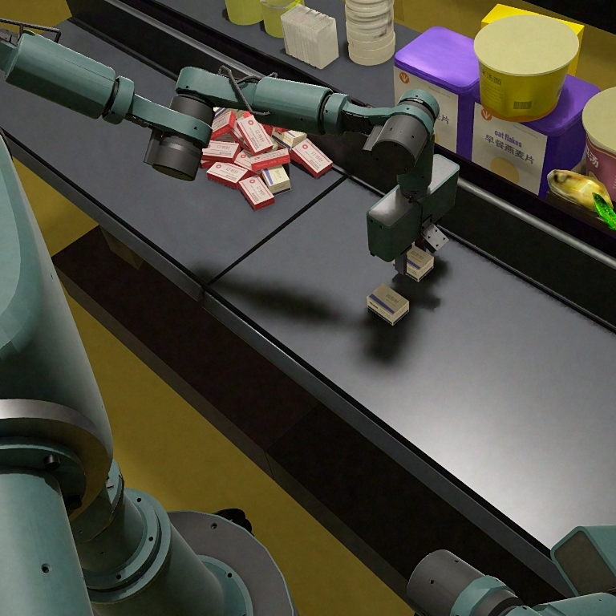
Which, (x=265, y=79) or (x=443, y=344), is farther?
(x=443, y=344)

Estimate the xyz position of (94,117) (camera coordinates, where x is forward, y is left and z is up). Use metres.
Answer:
(0.927, 0.263, 0.234)

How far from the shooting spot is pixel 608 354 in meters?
1.053

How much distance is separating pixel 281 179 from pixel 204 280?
23.5 centimetres

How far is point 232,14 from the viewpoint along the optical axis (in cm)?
166.7

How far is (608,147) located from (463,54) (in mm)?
311

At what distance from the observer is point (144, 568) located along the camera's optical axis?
3.255ft

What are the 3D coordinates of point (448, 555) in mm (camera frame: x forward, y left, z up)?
(584, -109, -192)

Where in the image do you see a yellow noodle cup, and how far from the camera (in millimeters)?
[521,89], 1043 millimeters

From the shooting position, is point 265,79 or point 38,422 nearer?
point 38,422

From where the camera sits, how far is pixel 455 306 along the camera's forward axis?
1135 mm

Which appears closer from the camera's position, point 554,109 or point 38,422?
point 38,422

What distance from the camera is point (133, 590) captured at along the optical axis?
3.239ft

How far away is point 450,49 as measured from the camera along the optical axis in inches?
47.94

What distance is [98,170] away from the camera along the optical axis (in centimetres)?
142.6

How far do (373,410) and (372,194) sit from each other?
426 millimetres

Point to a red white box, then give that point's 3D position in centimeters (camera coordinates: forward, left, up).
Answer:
(258, 163), at (132.3, 8.7, 25.4)

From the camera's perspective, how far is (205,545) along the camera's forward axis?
4.718 ft

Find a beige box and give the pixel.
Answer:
(417,266)

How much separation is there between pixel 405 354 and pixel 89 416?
56.6 centimetres
